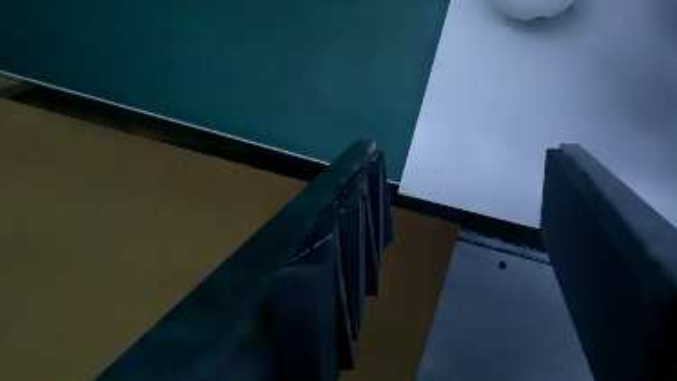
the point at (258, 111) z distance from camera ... 7.6 inches.
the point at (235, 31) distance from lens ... 7.7 inches.
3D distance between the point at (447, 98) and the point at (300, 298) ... 6.0 inches.
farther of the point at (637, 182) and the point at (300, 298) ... The point at (637, 182).
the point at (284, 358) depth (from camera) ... 1.8 inches.
